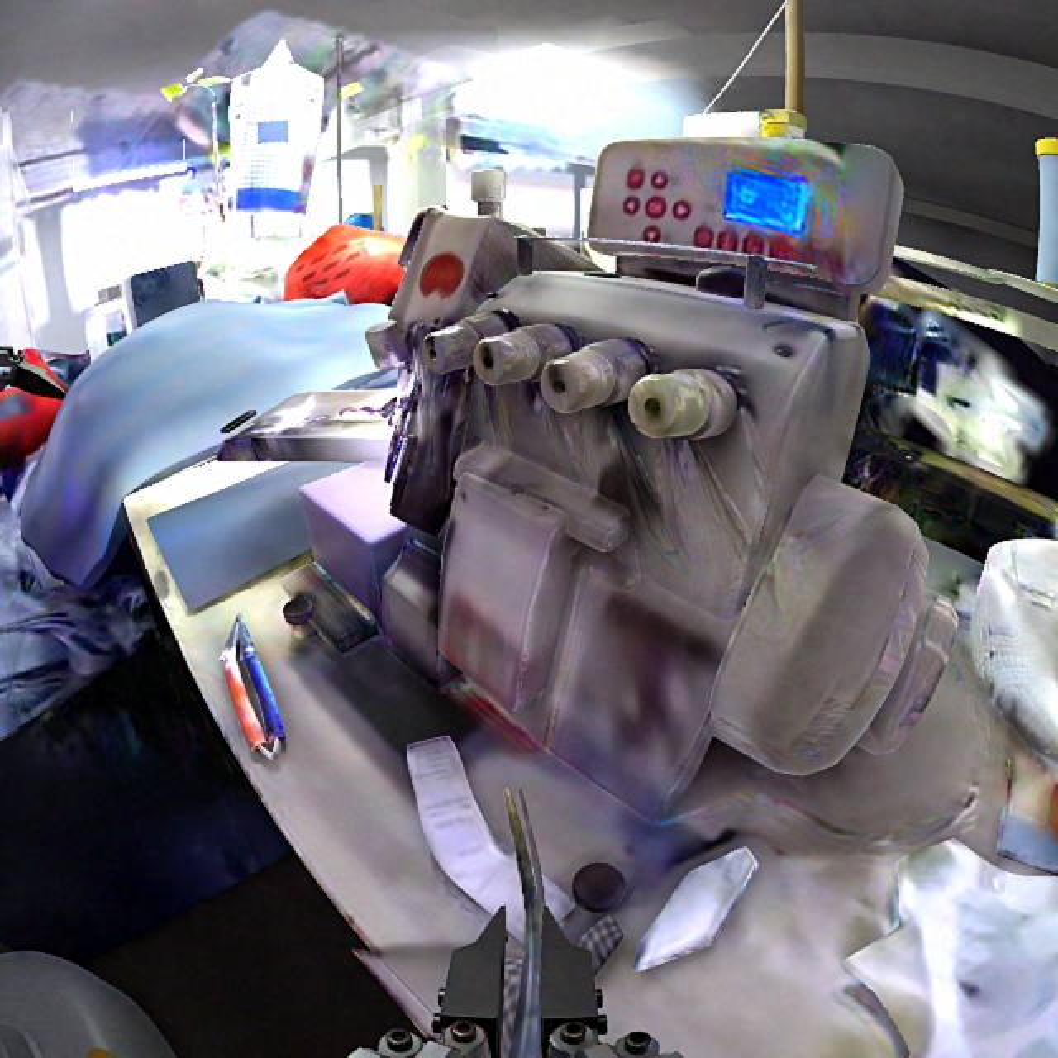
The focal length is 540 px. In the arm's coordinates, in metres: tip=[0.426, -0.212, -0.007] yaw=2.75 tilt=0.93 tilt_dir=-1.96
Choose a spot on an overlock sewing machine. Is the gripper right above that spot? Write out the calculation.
Overlock sewing machine: pixel (721, 622)
Spot straight below the gripper: (523, 955)
Error right in the picture ≈ 0.078 m
Error up in the picture ≈ 0.094 m
Picture right, in the arm's axes = (cos(yaw), sin(yaw)) = (cos(2.75), sin(2.75)) = (-0.924, 0.382)
Picture up, in the arm's axes = (-sin(yaw), cos(yaw)) = (-0.382, -0.924)
Move = error right × picture right + error up × picture up = 0.078 × (-0.924, 0.382) + 0.094 × (-0.382, -0.924) = (-0.108, -0.057) m
Goal = tip + move = (0.426, -0.212) + (-0.108, -0.057) = (0.318, -0.269) m
Distance to move = √((-0.108)² + (-0.057)²) = 0.122 m
Lined up (within 0.02 m)? 0.122 ≥ 0.02, so no
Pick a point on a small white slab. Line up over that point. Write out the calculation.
Small white slab: pixel (681, 926)
Spot straight below the gripper: (523, 955)
Error right in the picture ≈ 0.066 m
Error up in the picture ≈ 0.006 m
Picture right, in the arm's axes = (cos(yaw), sin(yaw)) = (cos(2.75), sin(2.75)) = (-0.924, 0.382)
Picture up, in the arm's axes = (-sin(yaw), cos(yaw)) = (-0.382, -0.924)
Move = error right × picture right + error up × picture up = 0.066 × (-0.924, 0.382) + 0.006 × (-0.382, -0.924) = (-0.063, 0.020) m
Goal = tip + move = (0.426, -0.212) + (-0.063, 0.020) = (0.363, -0.192) m
Distance to move = √((-0.063)² + 0.020²) = 0.066 m
Lined up before moving (within 0.02 m)? 0.066 ≥ 0.02, so no
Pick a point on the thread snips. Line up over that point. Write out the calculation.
Thread snips: pixel (255, 728)
Spot straight below the gripper: (523, 955)
Error right in the picture ≈ -0.155 m
Error up in the picture ≈ 0.111 m
Picture right, in the arm's axes = (cos(yaw), sin(yaw)) = (cos(2.75), sin(2.75)) = (-0.924, 0.382)
Picture up, in the arm's axes = (-sin(yaw), cos(yaw)) = (-0.382, -0.924)
Move = error right × picture right + error up × picture up = -0.155 × (-0.924, 0.382) + 0.111 × (-0.382, -0.924) = (0.101, -0.162) m
Goal = tip + move = (0.426, -0.212) + (0.101, -0.162) = (0.527, -0.374) m
Distance to move = √(0.101² + (-0.162)²) = 0.191 m
Lined up before moving (within 0.02 m)? 0.191 ≥ 0.02, so no
